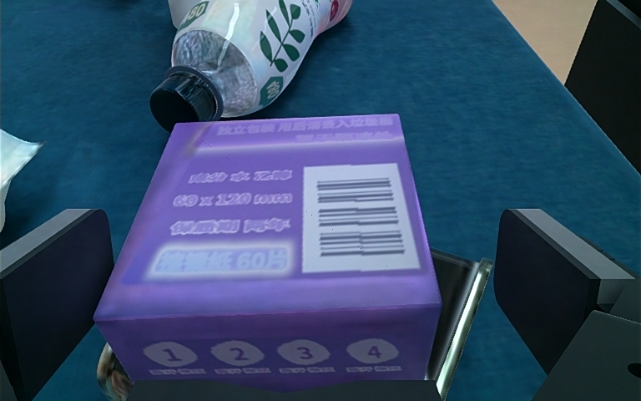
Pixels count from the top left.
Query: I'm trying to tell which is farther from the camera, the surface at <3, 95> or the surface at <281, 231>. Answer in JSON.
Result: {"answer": "surface at <3, 95>"}
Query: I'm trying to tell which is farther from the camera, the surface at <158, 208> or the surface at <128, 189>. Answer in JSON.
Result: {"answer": "surface at <128, 189>"}
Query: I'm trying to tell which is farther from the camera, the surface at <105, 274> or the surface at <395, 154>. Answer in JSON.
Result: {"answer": "surface at <395, 154>"}
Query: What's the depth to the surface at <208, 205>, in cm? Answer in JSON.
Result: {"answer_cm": 12.3}
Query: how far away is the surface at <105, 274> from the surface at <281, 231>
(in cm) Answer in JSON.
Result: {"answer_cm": 3.9}
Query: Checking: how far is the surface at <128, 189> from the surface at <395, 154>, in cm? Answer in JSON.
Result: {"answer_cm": 17.6}
